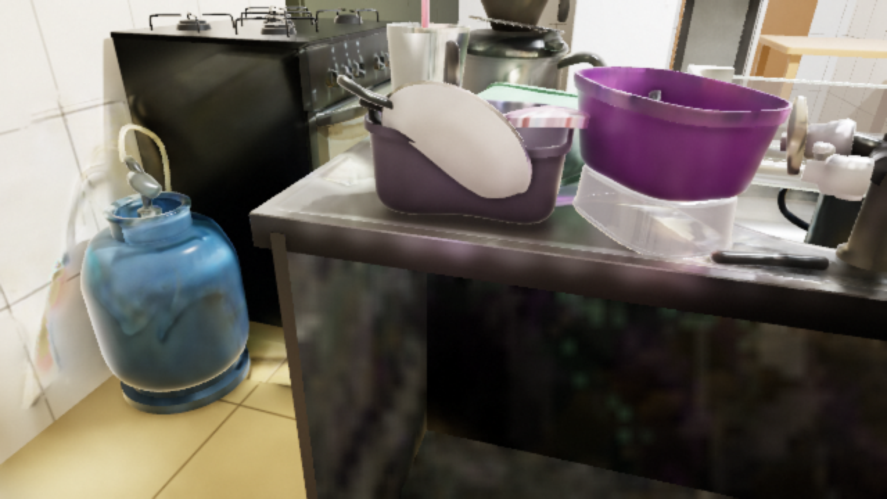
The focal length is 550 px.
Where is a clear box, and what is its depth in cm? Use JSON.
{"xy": [695, 236], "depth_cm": 44.6}
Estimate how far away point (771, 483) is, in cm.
100.1
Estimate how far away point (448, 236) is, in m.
0.457
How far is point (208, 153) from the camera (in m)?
1.414
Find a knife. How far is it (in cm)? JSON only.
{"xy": [736, 257], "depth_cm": 43.3}
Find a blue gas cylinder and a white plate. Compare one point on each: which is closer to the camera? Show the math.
Blue gas cylinder: pixel (182, 334), depth ≈ 129.0 cm
White plate: pixel (477, 136), depth ≈ 43.4 cm
Comparison: 43.4 < 129.0
Closer to the camera: white plate
